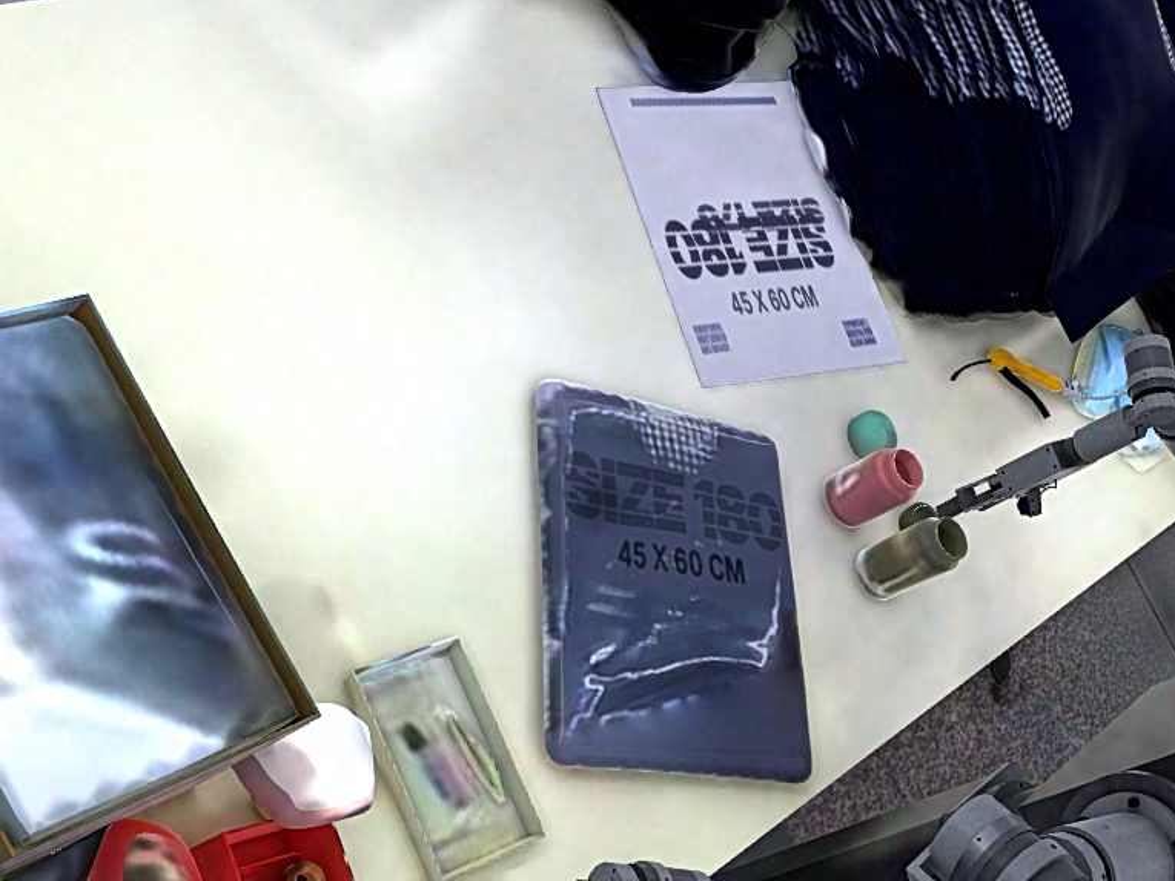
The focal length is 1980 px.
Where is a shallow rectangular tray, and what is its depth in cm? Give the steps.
Location: (446, 851)
Edge pixels: (398, 655), (489, 862)
Size in pixels = sqrt((489 - 398)^2 + (862 - 655)^2) = 226 px
True size: about 23.5 cm
Depth = focal length * true size / size in pixels = 1980 * 23.5 / 226 = 205.9 cm
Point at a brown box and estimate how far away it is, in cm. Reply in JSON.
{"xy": [39, 312], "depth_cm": 169.8}
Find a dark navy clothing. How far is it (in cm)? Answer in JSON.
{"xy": [1138, 217], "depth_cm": 316.3}
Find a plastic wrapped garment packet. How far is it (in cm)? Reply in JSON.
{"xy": [685, 620], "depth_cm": 234.3}
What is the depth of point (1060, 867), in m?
1.682
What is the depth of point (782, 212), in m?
2.826
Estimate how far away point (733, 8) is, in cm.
271.7
